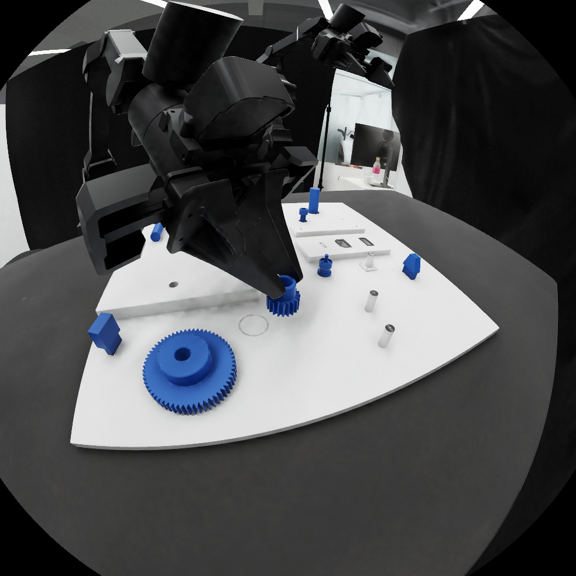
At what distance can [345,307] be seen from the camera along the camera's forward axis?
0.203m

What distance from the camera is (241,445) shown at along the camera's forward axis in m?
0.113

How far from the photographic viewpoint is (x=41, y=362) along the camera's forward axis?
0.123 meters

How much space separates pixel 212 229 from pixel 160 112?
0.102 metres

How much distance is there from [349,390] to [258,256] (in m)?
0.100

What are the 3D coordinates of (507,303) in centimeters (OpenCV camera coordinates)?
(31.0, 2.3, 23.3)

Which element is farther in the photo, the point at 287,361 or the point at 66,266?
the point at 66,266

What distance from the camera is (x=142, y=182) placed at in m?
0.085

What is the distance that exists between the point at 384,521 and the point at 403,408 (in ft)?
0.253

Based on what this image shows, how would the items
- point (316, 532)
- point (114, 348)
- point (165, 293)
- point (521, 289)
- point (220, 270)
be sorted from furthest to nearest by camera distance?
point (521, 289), point (220, 270), point (165, 293), point (114, 348), point (316, 532)

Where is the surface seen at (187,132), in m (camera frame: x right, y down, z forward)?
(-0.056, -0.087, 0.105)

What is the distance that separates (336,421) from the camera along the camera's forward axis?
12.9 cm

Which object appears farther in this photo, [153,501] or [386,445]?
[386,445]

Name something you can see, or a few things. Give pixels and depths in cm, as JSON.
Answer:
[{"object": "large blue toothed wheel", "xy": [190, 360], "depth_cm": 12.6}]

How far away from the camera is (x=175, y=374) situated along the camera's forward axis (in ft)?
0.382

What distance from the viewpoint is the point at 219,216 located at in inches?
4.74

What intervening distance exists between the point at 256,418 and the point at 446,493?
0.425 feet

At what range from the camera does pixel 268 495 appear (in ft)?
0.296
